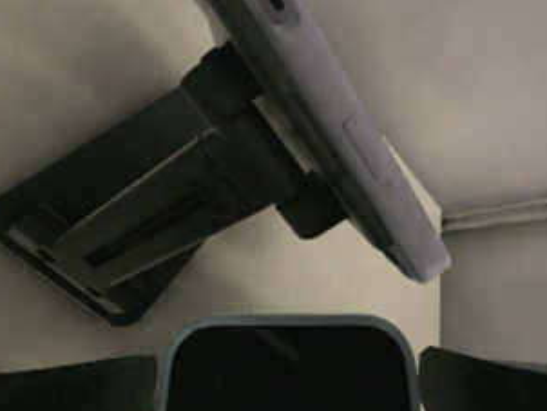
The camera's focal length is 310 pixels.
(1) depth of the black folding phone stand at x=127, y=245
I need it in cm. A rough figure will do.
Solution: That's 11 centimetres.
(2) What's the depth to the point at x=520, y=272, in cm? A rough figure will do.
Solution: The depth is 39 centimetres.
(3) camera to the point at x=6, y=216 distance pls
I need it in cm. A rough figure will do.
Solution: 12 centimetres.
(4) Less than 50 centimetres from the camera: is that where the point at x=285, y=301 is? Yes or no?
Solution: yes
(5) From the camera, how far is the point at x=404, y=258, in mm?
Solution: 90 millimetres from the camera.
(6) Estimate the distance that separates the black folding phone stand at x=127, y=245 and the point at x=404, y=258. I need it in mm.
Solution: The distance is about 90 millimetres.
